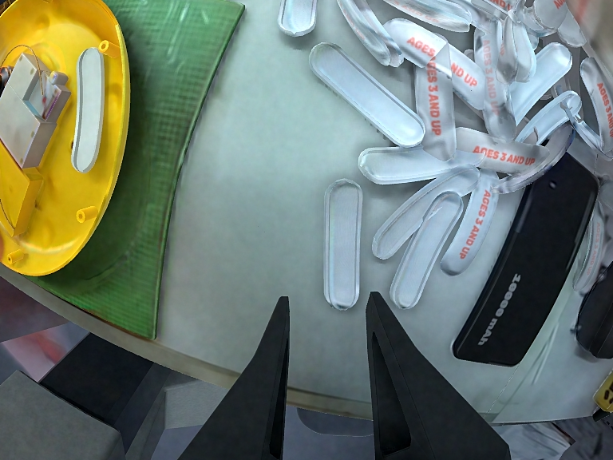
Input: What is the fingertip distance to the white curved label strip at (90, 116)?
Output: ~16.3 centimetres
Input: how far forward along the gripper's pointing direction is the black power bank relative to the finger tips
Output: ~3.8 centimetres
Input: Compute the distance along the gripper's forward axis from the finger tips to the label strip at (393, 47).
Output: ~8.5 centimetres
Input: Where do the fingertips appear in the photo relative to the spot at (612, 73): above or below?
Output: below
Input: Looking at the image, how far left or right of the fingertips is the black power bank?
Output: 13.2 centimetres to the right
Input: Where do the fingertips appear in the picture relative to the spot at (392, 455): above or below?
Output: above
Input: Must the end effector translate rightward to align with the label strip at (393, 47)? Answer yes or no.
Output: yes
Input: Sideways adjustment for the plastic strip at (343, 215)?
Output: 1.1 centimetres to the right
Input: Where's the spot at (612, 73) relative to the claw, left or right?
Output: right
